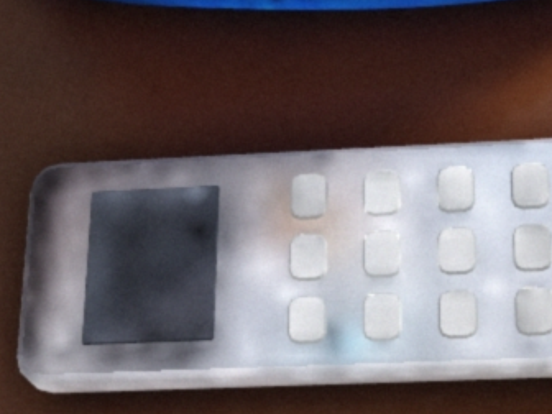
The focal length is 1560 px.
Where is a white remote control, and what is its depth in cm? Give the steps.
Pixel: (283, 229)
Endpoints: (388, 146), (400, 382)
Apparent span = √((400 − 388)² + (382 − 146)²) = 236 px
Actual span ≈ 4.5 cm
Distance = focal length × actual span ÷ apparent span = 1560 × 4.5 ÷ 236 = 29.7 cm
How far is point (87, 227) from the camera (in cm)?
29.1
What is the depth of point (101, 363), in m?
0.282
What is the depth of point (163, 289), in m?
0.285
